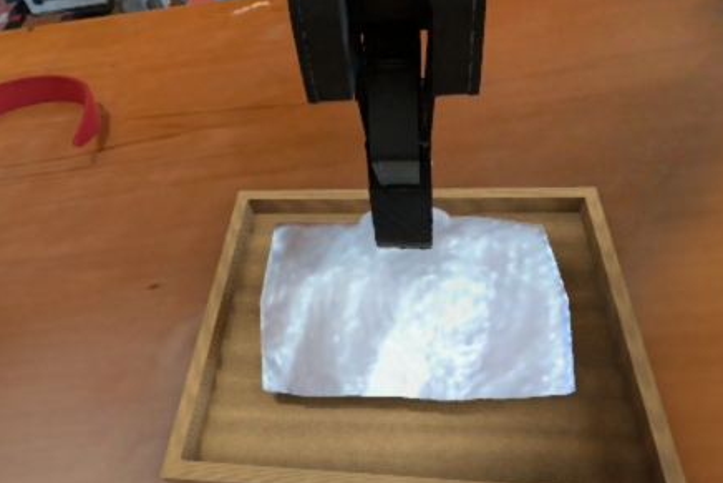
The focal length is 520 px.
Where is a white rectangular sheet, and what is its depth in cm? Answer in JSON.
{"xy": [491, 287], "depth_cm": 25.0}
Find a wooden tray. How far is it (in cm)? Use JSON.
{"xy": [645, 417], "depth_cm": 24.6}
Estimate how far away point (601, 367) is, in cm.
27.8
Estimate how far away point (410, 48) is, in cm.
17.6
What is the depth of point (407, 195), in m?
0.21
